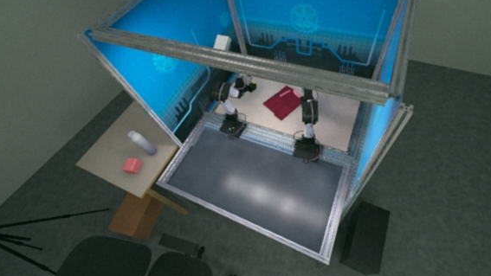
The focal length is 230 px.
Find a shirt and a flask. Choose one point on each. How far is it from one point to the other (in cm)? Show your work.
Shirt: pixel (288, 103), depth ≈ 189.7 cm
Flask: pixel (145, 147), depth ≈ 166.3 cm
Difference in the image plane ≈ 111.7 cm
Depth difference = 189.7 - 166.3 = 23.4 cm
Straight-line distance = √(difference in the image plane² + depth difference²) = √(111.7² + 23.4²) = 114.1 cm
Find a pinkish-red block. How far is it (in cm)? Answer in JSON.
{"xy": [130, 165], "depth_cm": 165.1}
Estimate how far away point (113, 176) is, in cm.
170.5
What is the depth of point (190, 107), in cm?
177.5
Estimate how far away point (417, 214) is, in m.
2.02
